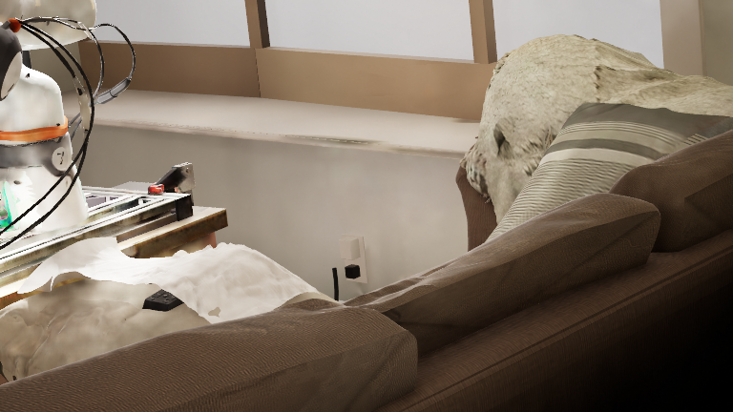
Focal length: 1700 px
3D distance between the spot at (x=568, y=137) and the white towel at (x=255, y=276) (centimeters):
81
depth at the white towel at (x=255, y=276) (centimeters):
229
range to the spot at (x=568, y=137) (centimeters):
290
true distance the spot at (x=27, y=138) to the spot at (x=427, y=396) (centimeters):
104
